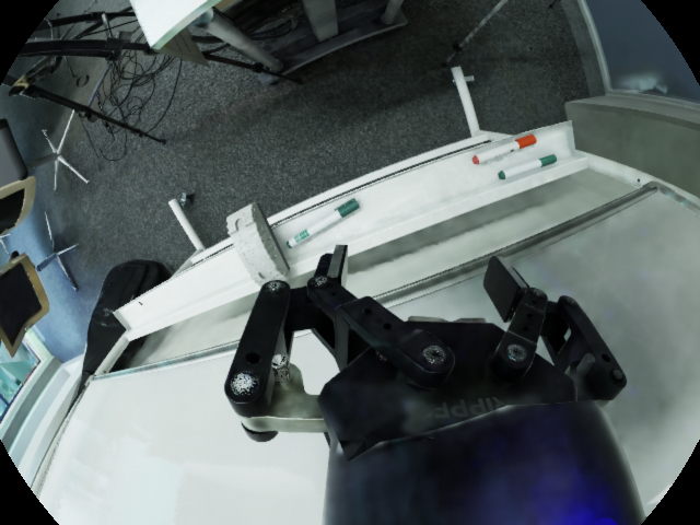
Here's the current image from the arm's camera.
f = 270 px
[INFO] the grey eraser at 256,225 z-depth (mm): 403
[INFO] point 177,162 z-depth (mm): 996
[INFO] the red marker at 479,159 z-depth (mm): 386
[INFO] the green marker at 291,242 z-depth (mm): 462
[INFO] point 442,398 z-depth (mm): 63
